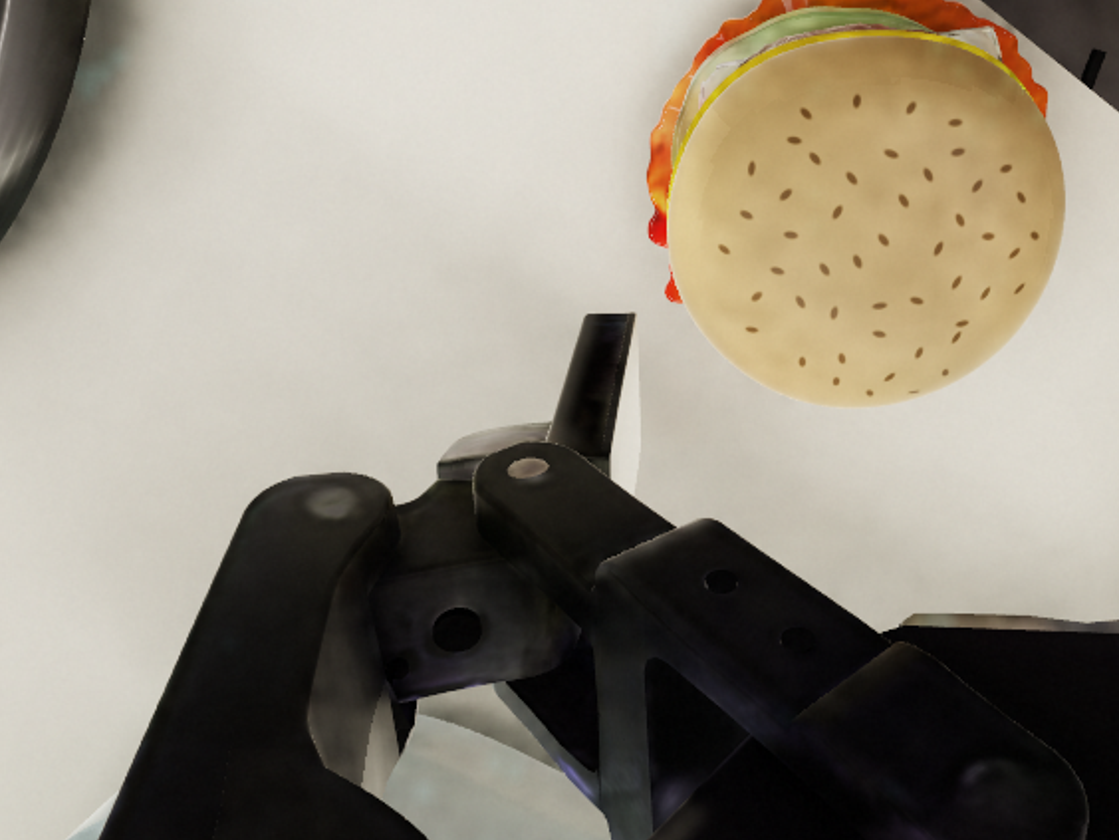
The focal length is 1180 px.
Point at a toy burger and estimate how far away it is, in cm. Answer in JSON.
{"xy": [832, 201], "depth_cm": 18.8}
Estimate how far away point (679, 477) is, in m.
0.275
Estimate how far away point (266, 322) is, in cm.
26.9
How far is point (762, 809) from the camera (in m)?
0.082
